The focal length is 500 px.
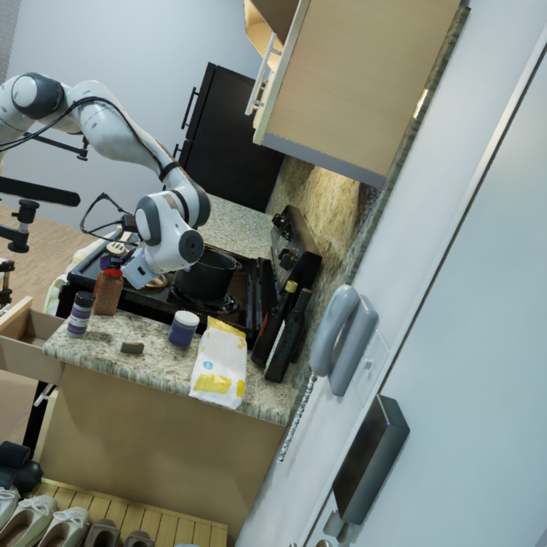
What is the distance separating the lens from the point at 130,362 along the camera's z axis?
3.908 feet

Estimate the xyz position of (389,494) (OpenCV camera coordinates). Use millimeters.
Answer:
(153, 292, 655)

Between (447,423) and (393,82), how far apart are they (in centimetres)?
74.0

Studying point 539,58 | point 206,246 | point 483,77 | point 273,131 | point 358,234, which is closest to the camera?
point 539,58

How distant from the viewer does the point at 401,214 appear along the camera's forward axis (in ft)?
3.236

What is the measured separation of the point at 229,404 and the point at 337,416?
28.8cm

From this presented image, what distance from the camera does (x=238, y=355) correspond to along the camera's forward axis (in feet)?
4.275

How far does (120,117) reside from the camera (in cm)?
112.2

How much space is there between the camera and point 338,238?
1.335 metres

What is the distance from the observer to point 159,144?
3.876 feet

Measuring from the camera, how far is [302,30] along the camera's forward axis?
3.300ft

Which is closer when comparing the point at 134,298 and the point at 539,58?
the point at 539,58

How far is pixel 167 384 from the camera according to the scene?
3.873ft

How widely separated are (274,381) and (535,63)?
95.7 centimetres

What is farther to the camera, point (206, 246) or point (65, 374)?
point (206, 246)

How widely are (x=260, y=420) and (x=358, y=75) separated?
855 millimetres

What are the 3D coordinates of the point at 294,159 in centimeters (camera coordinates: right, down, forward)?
(12.6, -68.4, 299.0)
